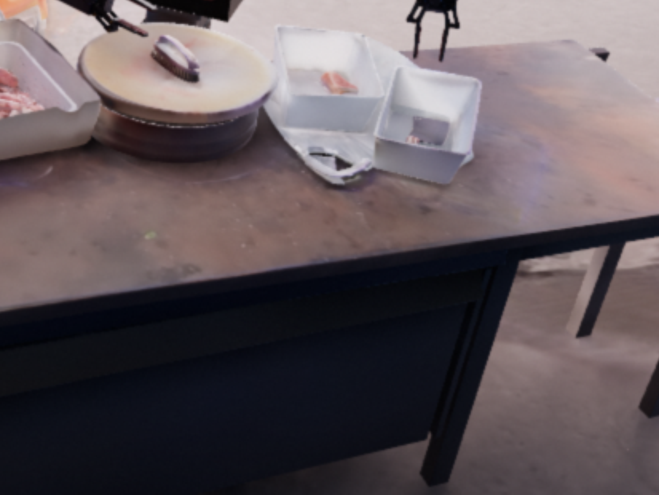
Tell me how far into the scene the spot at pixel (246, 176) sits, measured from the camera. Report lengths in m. 2.57 metres
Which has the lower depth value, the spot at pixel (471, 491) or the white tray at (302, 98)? the white tray at (302, 98)
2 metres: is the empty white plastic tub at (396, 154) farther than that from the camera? yes
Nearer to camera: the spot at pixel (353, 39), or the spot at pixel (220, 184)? the spot at pixel (220, 184)
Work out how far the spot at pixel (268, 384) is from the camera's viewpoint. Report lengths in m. 2.59 metres
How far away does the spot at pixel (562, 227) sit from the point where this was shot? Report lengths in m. 2.62 metres
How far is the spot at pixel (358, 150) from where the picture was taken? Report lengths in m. 2.70 metres
